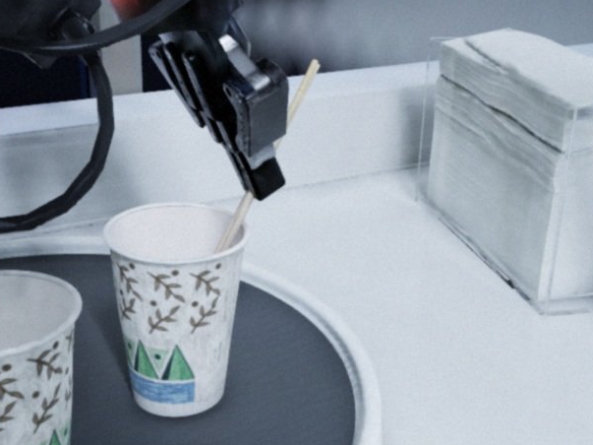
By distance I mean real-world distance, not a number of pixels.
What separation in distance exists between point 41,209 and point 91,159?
1.02 inches

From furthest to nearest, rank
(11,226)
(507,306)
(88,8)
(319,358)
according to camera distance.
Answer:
(507,306) > (319,358) > (88,8) > (11,226)

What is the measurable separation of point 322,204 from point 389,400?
359mm

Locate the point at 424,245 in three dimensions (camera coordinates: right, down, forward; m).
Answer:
(0.122, 0.022, 0.830)

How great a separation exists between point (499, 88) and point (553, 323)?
0.209 m

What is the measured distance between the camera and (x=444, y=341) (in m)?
0.667

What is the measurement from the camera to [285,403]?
55.1 cm

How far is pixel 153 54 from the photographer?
520 mm

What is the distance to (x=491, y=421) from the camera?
574 mm

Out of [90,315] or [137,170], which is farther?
[137,170]

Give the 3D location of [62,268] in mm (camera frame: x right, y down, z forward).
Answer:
(-196, 38, 719)

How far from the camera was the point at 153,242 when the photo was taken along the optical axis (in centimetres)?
55.5

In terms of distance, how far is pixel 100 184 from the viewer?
844 mm

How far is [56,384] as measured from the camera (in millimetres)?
417

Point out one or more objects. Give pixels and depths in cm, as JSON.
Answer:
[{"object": "clear napkin holder", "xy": [563, 267], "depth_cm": 68.9}, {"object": "wooden stirrer", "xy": [235, 228], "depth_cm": 52.2}]

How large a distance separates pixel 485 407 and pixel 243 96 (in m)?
0.291

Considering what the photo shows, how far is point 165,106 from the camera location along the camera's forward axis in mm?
881

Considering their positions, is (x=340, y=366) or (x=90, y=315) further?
(x=90, y=315)
